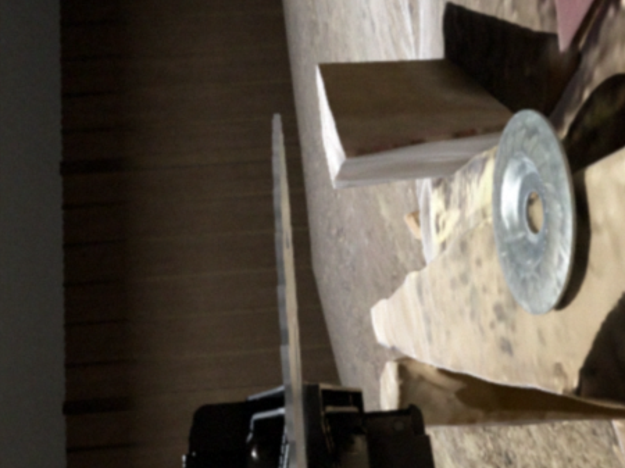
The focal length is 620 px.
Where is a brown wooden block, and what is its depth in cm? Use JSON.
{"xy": [364, 139], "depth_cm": 34.5}
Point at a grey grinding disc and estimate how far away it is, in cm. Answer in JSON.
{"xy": [543, 263], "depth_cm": 26.3}
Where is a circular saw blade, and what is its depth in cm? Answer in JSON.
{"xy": [293, 438], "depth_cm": 9.1}
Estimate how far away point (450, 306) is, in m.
0.48
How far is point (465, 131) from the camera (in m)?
0.34
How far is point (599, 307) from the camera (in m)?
0.24
